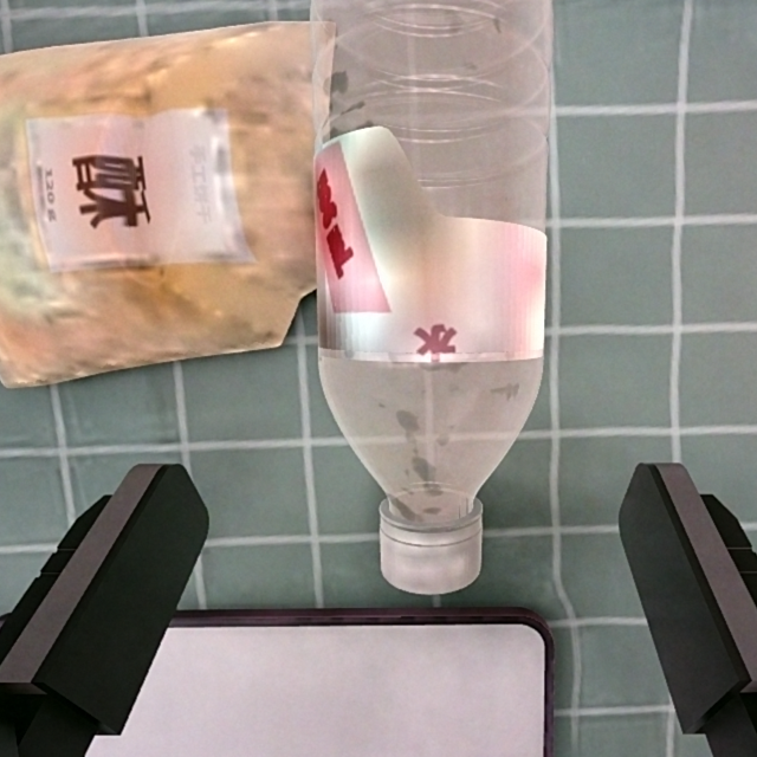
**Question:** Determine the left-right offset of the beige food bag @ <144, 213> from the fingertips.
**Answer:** 0.086m to the left

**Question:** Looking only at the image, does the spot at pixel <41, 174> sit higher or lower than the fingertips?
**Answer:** higher

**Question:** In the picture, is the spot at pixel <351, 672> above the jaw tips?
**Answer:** no

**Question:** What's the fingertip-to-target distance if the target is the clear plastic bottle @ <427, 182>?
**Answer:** 0.062m

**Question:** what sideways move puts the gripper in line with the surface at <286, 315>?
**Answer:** 0.047m to the left

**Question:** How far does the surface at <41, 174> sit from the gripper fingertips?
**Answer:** 0.145m

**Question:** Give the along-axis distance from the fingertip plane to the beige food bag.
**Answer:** 0.080m

